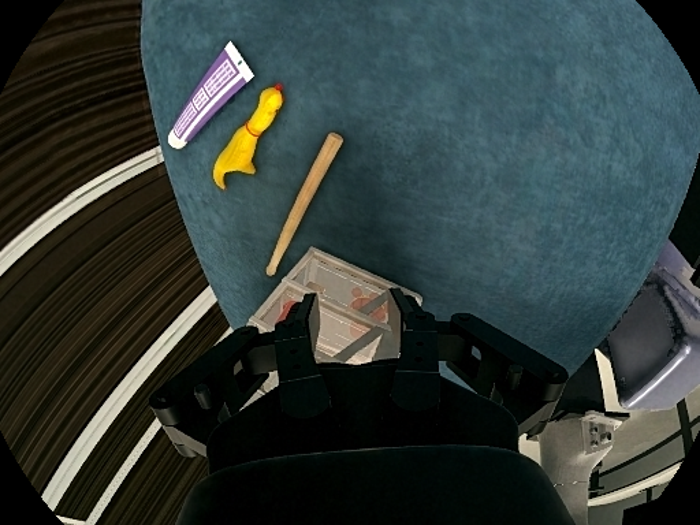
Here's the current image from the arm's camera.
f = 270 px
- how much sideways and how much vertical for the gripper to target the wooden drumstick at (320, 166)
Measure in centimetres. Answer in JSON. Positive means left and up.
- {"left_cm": 3, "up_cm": 9}
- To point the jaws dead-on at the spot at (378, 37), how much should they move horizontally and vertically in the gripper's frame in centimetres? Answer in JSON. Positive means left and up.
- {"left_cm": -2, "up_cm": 20}
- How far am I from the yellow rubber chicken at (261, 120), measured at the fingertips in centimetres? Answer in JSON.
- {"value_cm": 21}
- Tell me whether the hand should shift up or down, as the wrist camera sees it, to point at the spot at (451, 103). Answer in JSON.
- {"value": "up"}
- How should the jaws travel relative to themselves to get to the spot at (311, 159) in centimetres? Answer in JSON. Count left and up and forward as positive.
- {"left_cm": 4, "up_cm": 10, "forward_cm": 14}
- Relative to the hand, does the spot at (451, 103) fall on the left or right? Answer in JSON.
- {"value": "right"}
